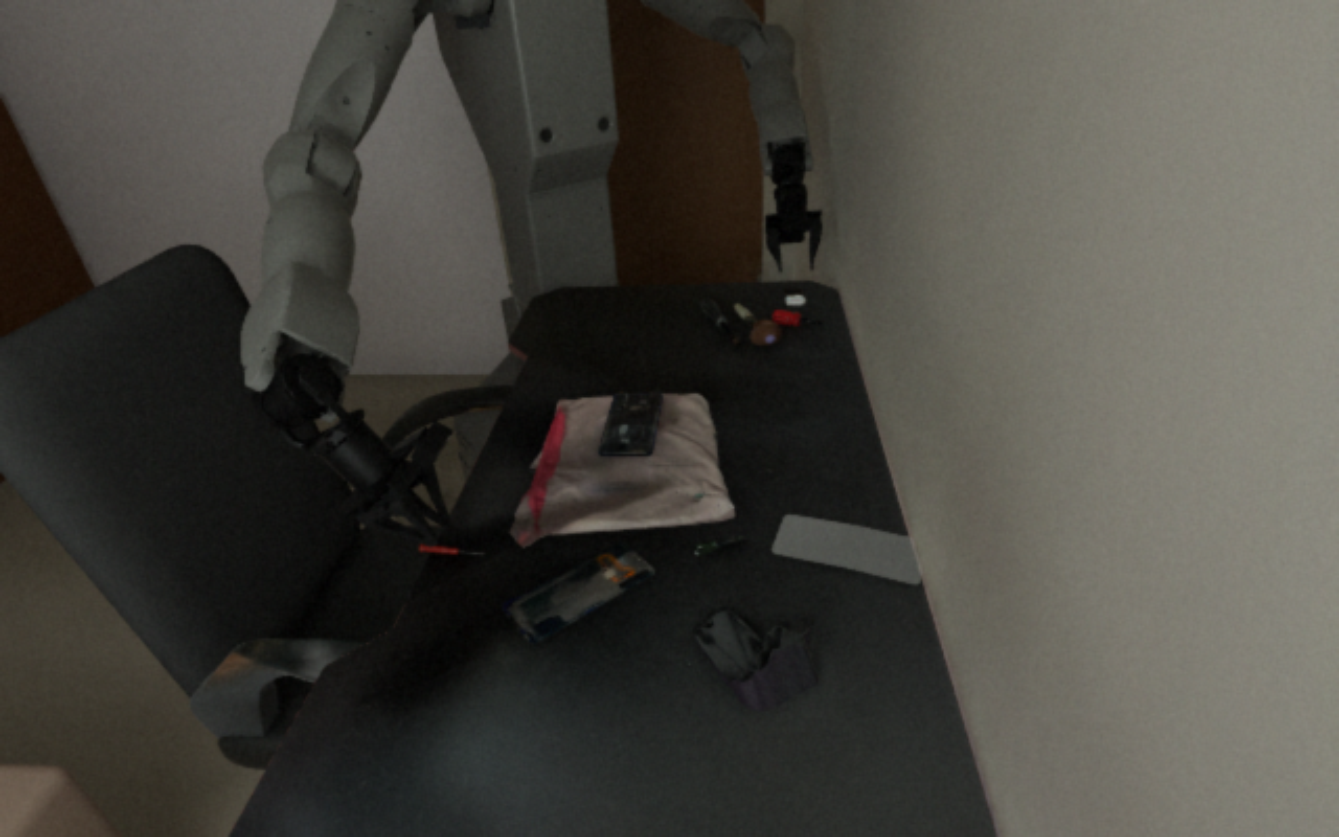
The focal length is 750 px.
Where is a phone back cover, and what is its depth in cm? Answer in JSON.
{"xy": [557, 607], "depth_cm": 78.8}
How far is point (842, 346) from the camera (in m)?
1.252
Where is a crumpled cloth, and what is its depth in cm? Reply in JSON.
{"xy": [773, 676], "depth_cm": 67.7}
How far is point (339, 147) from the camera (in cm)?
103.7
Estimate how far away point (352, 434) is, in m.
0.786
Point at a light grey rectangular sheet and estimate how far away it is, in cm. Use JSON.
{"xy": [816, 532], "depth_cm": 86.3}
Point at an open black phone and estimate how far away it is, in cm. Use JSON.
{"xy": [620, 427], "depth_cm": 105.6}
